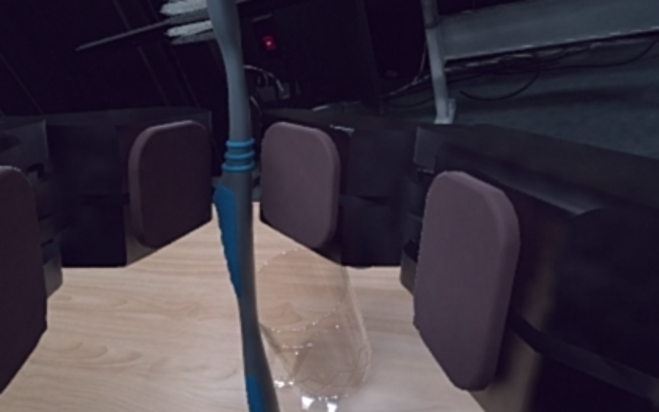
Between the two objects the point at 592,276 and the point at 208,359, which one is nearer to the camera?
the point at 592,276

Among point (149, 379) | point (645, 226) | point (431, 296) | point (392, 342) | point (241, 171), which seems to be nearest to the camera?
point (645, 226)

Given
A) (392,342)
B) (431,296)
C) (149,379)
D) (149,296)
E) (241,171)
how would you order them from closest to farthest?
(431,296) → (241,171) → (392,342) → (149,379) → (149,296)

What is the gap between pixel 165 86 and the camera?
5.457 ft

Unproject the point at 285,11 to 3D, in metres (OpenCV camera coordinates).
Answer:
(-0.198, -0.845, 1.930)

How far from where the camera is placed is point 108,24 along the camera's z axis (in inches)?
61.09

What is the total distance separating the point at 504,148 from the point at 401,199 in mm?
32

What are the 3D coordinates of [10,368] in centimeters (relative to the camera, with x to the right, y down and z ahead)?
(-4.5, 2.3, 5.8)

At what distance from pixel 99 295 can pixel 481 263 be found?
56.9 centimetres

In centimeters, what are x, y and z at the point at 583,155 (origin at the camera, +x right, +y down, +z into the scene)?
(3.7, -0.8, 7.3)

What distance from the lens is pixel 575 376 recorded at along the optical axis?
0.178 feet

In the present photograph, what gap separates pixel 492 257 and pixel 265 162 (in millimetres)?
77

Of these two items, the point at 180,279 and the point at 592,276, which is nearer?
the point at 592,276

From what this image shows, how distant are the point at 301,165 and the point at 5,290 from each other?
7.0cm

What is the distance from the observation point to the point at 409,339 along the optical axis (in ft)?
1.259

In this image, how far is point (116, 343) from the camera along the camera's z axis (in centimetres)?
45.9

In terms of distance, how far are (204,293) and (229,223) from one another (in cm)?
38.4

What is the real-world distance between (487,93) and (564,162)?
1932 mm

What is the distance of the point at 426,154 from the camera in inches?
3.72

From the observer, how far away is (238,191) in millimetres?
126

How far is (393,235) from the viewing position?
0.359 ft

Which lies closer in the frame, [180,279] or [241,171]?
[241,171]

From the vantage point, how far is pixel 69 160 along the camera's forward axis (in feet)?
0.292
